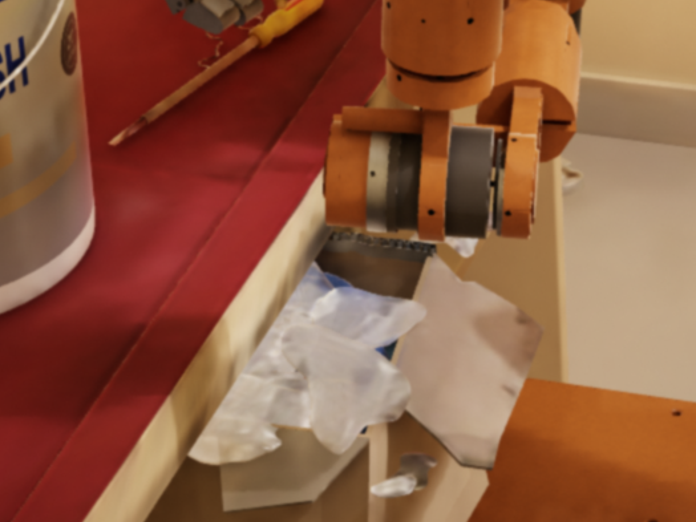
The segment joining the long yellow handled screwdriver seen at (266, 33) and point (214, 268) has a length of 0.4 m.
Comparing the long yellow handled screwdriver seen at (266, 33) with point (557, 225), the nearer to the camera is the long yellow handled screwdriver seen at (266, 33).
The photo places point (488, 494) at a depth of 3.1 m.
The straight-line distance between point (124, 433) and point (470, 457) is 0.3 m.
Along the camera's viewing axis, point (124, 433) is 2.4 m out.
